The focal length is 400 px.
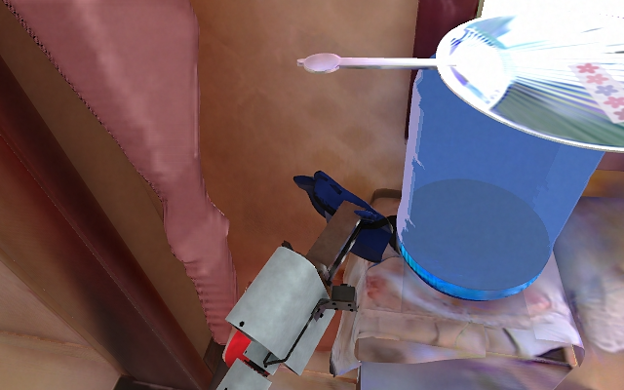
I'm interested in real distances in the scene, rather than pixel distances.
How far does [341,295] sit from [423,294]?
0.193 metres

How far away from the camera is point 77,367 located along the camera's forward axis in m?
1.354

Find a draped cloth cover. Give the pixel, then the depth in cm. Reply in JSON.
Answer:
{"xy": [392, 354], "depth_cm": 53.2}

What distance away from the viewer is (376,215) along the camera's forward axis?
45.9 cm

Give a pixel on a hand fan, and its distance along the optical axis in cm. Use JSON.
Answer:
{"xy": [525, 50], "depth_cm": 41.5}

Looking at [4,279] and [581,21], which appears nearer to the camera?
[581,21]

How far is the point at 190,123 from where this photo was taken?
0.543 meters

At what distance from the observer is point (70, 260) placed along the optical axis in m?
0.780

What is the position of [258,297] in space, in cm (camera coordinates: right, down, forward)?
(-4.7, 9.0, 34.9)

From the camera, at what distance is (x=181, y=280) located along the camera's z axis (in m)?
1.059

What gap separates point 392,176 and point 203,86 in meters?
0.355

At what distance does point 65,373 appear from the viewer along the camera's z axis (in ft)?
4.396

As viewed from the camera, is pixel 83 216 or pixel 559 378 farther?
pixel 83 216

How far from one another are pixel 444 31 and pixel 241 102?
0.327m

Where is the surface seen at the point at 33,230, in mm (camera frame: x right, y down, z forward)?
(-508, 65, 724)

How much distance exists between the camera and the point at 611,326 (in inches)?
20.35

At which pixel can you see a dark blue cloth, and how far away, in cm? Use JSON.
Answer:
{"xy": [369, 238], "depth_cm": 50.7}

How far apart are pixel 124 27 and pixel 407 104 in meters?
0.387

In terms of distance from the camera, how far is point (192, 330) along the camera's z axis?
1142 millimetres

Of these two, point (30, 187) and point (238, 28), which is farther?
point (30, 187)
